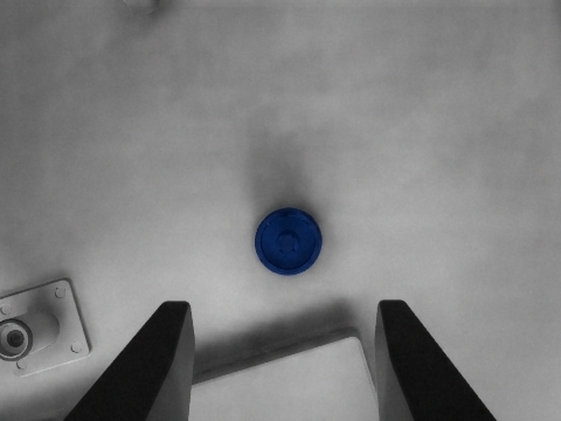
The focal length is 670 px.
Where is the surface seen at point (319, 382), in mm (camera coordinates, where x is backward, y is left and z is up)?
(-139, -8, -36)

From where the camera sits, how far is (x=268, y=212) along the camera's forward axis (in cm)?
14.8

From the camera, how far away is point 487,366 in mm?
146

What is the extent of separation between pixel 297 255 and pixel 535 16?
76 mm

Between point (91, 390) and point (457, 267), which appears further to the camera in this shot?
point (457, 267)

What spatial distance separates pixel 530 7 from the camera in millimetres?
147

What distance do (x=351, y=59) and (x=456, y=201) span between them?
3.9 cm

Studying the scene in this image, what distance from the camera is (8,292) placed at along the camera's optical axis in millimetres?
149

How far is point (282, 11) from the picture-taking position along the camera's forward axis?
0.488 ft

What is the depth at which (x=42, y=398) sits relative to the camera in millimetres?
149

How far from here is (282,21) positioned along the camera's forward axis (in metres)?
0.149

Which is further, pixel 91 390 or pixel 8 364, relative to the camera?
pixel 8 364

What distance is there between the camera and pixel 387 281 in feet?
0.481

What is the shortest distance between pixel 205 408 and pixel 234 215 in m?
0.041

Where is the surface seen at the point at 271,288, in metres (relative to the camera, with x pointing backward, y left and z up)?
(-0.148, 0.002, -0.017)

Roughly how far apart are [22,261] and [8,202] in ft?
0.044
